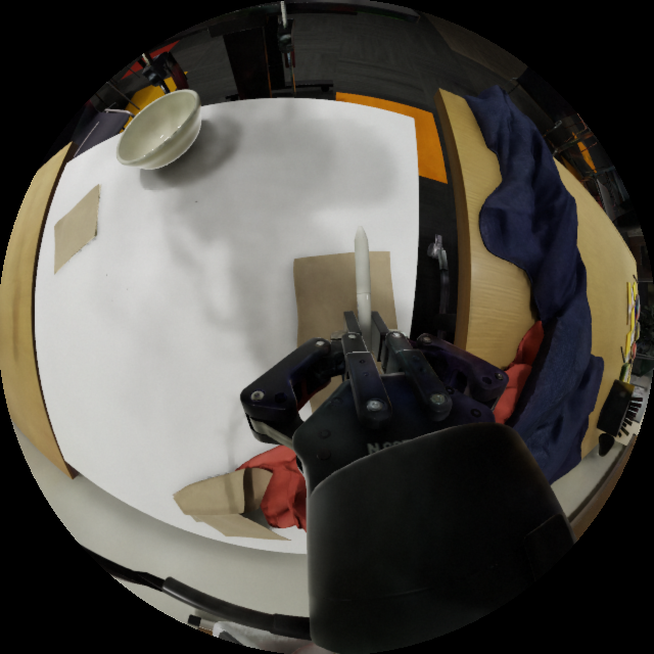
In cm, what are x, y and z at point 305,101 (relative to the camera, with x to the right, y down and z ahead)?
(-3.1, -32.0, 20.8)

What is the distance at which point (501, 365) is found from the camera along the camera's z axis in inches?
10.20

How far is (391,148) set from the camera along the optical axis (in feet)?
0.732

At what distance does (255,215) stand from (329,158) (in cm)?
11.3

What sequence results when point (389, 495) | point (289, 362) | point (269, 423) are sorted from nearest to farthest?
point (389, 495), point (269, 423), point (289, 362)

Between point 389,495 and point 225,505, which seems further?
point 225,505

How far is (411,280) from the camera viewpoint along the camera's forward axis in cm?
24.0

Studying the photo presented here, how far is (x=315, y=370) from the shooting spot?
0.128 meters

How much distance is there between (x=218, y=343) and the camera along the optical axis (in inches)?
9.13

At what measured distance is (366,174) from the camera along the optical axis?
22.5 centimetres

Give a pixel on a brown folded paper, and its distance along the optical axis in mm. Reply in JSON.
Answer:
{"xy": [221, 506], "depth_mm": 209}

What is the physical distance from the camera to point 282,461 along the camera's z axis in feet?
0.742

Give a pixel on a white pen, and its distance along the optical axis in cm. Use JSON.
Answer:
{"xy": [365, 277], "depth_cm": 15.6}

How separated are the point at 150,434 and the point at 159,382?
0.097 meters

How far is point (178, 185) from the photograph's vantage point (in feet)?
0.686

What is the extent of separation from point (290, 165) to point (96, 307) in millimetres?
341

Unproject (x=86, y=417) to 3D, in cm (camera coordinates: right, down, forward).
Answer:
(-44.5, 16.7, 22.3)

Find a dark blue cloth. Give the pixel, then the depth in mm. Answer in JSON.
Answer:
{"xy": [548, 399], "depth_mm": 161}

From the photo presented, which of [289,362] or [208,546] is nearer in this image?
[289,362]

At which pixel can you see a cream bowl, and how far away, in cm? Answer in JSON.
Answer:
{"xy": [166, 127], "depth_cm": 18.0}

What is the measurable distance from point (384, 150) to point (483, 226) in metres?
0.164
